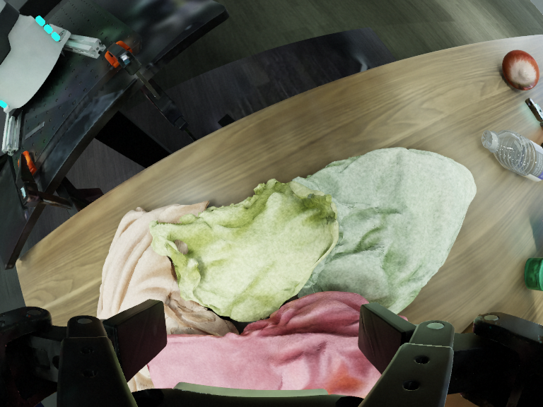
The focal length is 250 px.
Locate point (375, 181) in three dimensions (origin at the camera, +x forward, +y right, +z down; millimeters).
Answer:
(262, 115, -25)

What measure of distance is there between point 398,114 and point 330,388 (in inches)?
12.74

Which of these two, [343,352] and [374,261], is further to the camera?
[374,261]

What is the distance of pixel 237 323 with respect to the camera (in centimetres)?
26.7

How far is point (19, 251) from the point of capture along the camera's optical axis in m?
0.266

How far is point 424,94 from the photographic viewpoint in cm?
30.0

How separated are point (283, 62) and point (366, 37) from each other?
20.01 inches

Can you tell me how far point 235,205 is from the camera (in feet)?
0.889

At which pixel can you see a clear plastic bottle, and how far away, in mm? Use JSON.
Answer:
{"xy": [512, 158], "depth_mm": 230}

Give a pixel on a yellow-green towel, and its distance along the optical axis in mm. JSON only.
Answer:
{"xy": [220, 263], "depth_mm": 246}

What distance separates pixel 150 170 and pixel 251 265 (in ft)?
0.612

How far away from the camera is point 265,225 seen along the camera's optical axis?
241 mm

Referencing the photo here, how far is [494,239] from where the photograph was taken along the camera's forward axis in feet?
0.852

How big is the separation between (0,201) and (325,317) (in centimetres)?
55.7

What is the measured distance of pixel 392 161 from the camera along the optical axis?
26.8 centimetres

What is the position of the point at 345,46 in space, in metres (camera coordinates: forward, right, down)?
(1.093, 0.383, -0.811)

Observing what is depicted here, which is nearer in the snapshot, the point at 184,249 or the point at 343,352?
the point at 343,352

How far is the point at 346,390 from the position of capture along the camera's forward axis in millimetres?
144

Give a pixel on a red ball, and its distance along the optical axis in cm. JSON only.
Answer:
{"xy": [520, 66], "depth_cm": 23.9}
